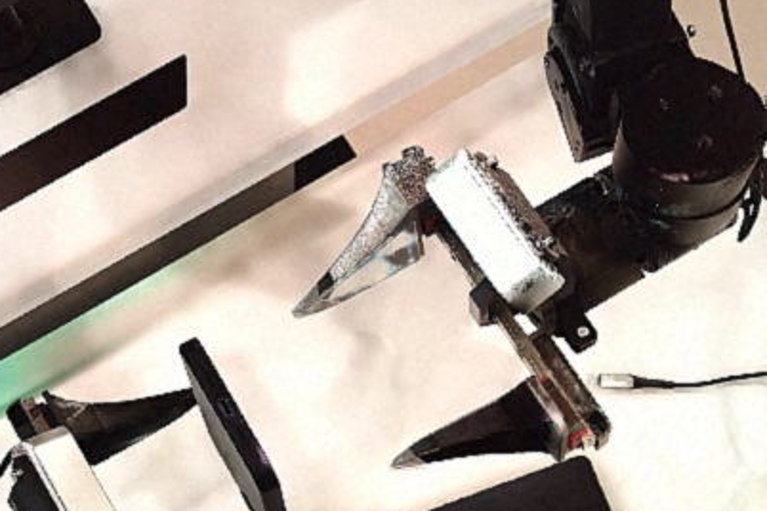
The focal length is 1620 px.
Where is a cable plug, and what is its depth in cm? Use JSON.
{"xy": [605, 382], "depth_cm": 97.3}
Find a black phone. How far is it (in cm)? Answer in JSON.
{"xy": [248, 464], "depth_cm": 71.3}
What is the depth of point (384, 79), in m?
0.992
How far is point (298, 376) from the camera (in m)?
1.006
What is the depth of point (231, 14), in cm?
100.9
